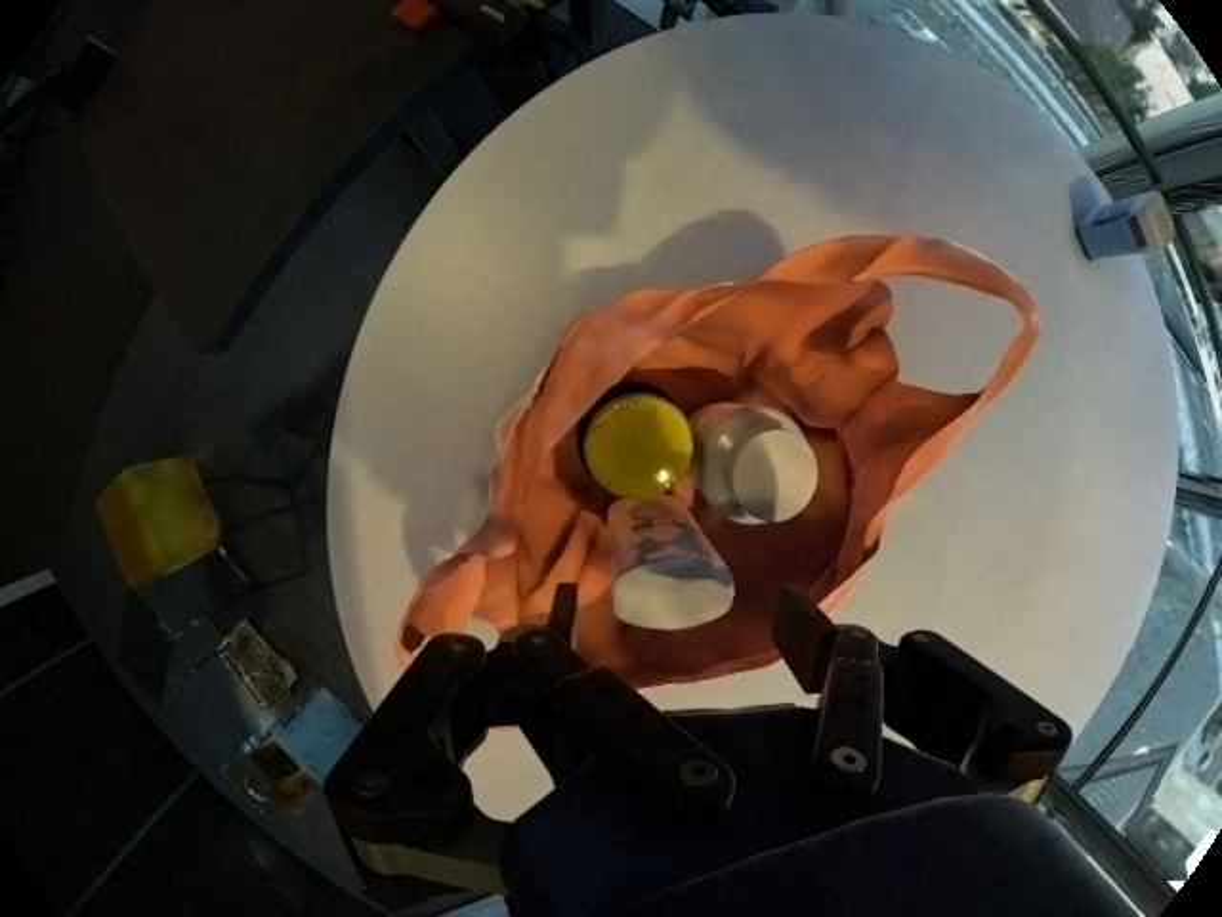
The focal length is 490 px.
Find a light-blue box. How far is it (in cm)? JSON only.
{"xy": [304, 734], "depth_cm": 124.5}
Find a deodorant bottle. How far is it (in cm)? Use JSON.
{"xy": [661, 512], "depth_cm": 24.8}
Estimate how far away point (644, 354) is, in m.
0.172
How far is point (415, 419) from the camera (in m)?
0.285
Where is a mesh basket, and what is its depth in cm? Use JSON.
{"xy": [237, 650], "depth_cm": 137.8}
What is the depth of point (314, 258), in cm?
126.3
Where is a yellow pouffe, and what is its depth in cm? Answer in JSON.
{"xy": [165, 524], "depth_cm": 109.0}
